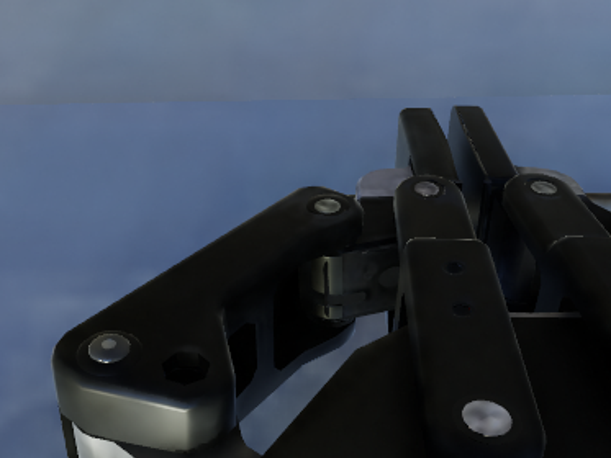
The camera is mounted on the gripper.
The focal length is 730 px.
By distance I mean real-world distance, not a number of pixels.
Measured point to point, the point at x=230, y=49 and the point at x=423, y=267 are 29.2 cm apart.
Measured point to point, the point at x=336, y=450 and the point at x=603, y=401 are 3.3 cm apart.
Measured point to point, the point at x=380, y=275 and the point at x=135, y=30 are 30.2 cm apart.
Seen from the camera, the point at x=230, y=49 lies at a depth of 37.0 cm.
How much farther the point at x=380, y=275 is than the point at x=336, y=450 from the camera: 4.5 cm.
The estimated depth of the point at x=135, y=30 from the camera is 38.6 cm.
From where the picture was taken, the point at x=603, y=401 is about 9.0 cm away.
